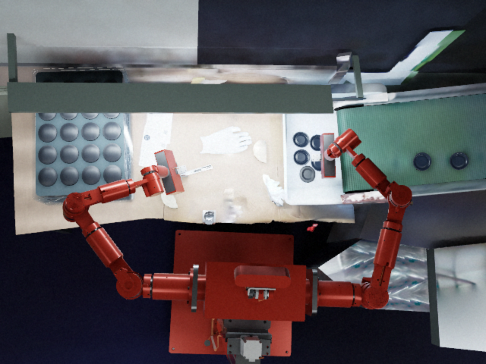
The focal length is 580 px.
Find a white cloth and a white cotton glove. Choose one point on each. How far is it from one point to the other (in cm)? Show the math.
White cloth: at (276, 198), depth: about 224.6 cm
White cotton glove: at (223, 143), depth: about 228.6 cm
Difference across the image: about 30.1 cm
Depth difference = 228.6 - 224.6 = 4.0 cm
Distance = sqrt(difference across the image^2 + depth difference^2) = sqrt(30.1^2 + 4.0^2) = 30.4 cm
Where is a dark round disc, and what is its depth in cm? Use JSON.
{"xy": [303, 139], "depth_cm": 231.8}
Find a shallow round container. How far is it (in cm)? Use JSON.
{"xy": [306, 171], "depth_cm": 230.0}
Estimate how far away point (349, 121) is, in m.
2.14
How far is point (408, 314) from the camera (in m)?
3.00
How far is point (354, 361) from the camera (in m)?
2.95
